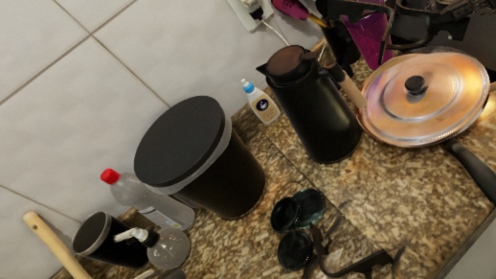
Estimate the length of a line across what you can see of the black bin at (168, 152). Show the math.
Real size ≈ 20.7 cm
Edges: (140, 181), (219, 102)
Apparent size = sqrt((219 - 140)^2 + (181 - 102)^2) = 112 px
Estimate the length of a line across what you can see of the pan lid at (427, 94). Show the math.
Real size ≈ 26.1 cm
Edges: (365, 126), (483, 67)
Apparent size = sqrt((483 - 365)^2 + (126 - 67)^2) = 132 px
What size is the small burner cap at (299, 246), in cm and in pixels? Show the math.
Real size ≈ 7.7 cm
Edges: (281, 265), (309, 236)
Apparent size = sqrt((309 - 281)^2 + (265 - 236)^2) = 40 px
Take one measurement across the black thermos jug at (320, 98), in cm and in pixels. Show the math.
Real size ≈ 15.2 cm
Edges: (288, 119), (352, 80)
Apparent size = sqrt((352 - 288)^2 + (119 - 80)^2) = 75 px
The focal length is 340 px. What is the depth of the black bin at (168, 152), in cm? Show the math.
Distance from the camera = focal length * real size / apparent size = 340 * 20.7 / 112 = 62.8 cm
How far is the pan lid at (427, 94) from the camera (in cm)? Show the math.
Distance from the camera = focal length * real size / apparent size = 340 * 26.1 / 132 = 67.2 cm
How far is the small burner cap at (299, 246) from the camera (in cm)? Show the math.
Distance from the camera = focal length * real size / apparent size = 340 * 7.7 / 40 = 65.5 cm
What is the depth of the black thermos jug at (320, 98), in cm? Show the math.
Distance from the camera = focal length * real size / apparent size = 340 * 15.2 / 75 = 68.9 cm
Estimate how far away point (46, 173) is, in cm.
70.2
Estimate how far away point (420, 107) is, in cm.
66.9
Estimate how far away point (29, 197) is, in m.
0.703
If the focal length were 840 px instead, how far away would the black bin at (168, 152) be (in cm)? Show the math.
Distance from the camera = focal length * real size / apparent size = 840 * 20.7 / 112 = 155.2 cm
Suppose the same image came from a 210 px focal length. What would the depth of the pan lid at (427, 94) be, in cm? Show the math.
Distance from the camera = focal length * real size / apparent size = 210 * 26.1 / 132 = 41.5 cm
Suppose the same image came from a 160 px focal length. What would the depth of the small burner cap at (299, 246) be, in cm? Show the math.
Distance from the camera = focal length * real size / apparent size = 160 * 7.7 / 40 = 30.8 cm
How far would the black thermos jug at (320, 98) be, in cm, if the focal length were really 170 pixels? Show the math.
Distance from the camera = focal length * real size / apparent size = 170 * 15.2 / 75 = 34.5 cm
